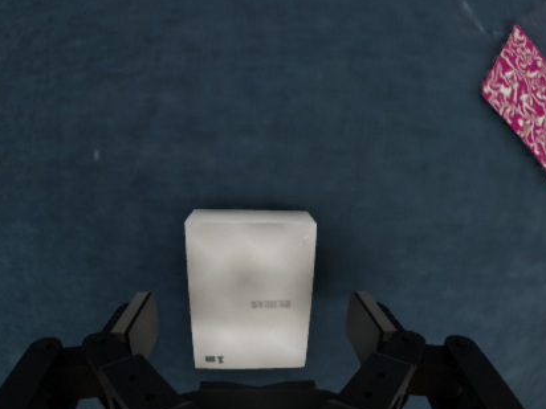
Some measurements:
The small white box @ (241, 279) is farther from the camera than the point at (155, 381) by 7 cm.
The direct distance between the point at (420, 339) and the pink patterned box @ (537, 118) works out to 16 cm.
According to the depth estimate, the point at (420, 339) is 10 cm from the camera.
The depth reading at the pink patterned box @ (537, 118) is 16 cm.
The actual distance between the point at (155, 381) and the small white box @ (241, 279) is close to 8 cm.
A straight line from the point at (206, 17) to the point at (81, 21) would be 7 cm long.
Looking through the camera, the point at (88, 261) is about 16 cm away.
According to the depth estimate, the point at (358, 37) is 15 cm from the camera.
